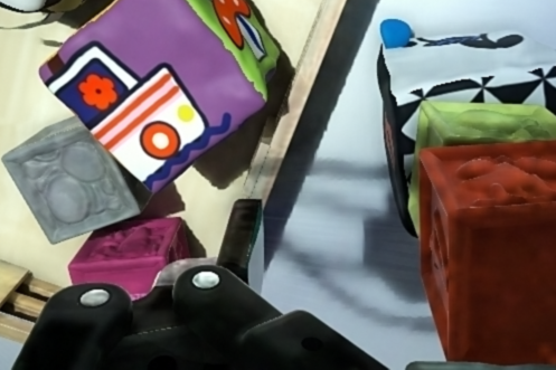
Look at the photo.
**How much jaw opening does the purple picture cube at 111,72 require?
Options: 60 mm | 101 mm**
101 mm

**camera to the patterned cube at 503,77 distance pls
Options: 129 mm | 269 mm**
269 mm

